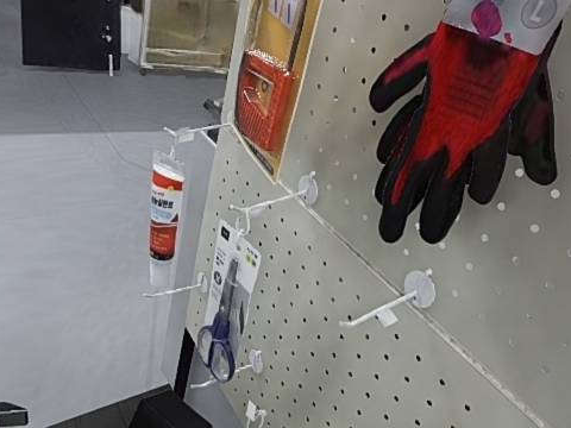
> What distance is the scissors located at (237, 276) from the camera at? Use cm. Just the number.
52.8
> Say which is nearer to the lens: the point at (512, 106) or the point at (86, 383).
point at (512, 106)
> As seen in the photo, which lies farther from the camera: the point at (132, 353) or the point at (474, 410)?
point at (132, 353)
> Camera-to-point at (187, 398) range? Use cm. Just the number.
101.2
